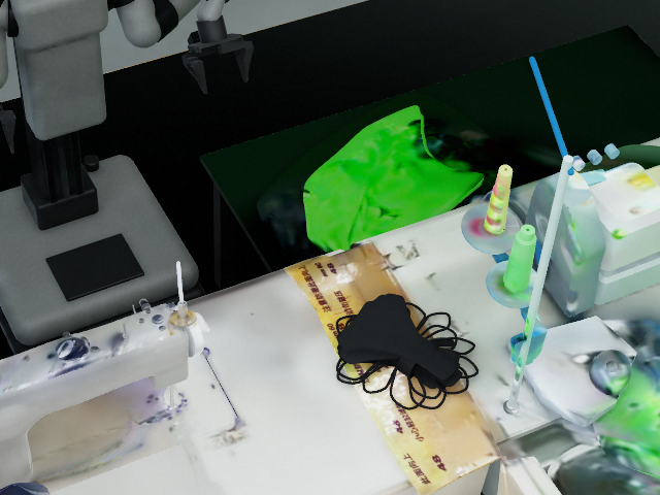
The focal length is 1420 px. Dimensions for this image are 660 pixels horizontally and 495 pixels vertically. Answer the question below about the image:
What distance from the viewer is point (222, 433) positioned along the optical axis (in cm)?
249.5

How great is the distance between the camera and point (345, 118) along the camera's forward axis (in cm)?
348.9

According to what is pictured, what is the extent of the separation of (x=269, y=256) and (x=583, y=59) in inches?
42.37

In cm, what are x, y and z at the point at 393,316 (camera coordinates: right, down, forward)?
(11.8, 12.7, 263.3)

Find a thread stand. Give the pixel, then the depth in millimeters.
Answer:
(532, 336), 2431 millimeters

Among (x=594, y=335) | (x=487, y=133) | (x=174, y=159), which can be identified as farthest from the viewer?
(x=174, y=159)

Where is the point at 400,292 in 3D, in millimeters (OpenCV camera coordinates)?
(136, 86, 2729)

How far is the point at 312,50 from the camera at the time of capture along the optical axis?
435.2cm

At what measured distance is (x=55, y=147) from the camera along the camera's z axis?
3.369 metres

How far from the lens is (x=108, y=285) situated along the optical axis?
134.25 inches

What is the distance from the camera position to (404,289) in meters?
2.749

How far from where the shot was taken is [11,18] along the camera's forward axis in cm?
287.4

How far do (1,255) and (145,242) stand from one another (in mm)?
351

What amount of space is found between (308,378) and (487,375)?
0.330 metres

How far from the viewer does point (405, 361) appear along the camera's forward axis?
8.432 ft

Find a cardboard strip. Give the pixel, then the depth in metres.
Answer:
(420, 442), 2.497 metres

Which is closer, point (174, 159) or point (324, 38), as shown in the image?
point (174, 159)

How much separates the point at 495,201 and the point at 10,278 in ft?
4.566

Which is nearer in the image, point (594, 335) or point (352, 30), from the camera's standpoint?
point (594, 335)
